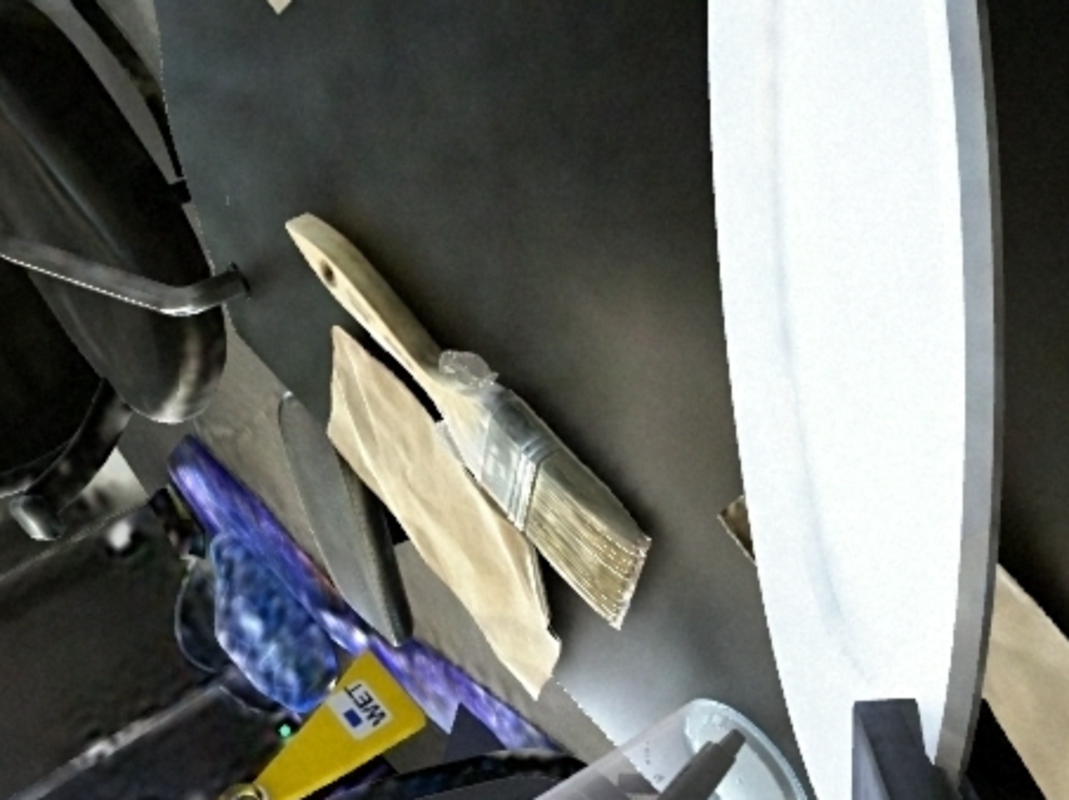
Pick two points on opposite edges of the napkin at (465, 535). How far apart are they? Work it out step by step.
True size: about 16.7 cm
Edges: (332, 364), (559, 656)
Apparent size = sqrt((559 - 332)^2 + (656 - 364)^2) = 370 px
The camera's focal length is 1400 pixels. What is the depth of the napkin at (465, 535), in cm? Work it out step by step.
Depth = focal length * true size / apparent size = 1400 * 16.7 / 370 = 63.2 cm
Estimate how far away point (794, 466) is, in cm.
27.5
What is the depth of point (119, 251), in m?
1.555
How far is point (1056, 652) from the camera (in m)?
0.347
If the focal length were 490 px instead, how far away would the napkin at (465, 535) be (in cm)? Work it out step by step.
Depth = focal length * true size / apparent size = 490 * 16.7 / 370 = 22.1 cm
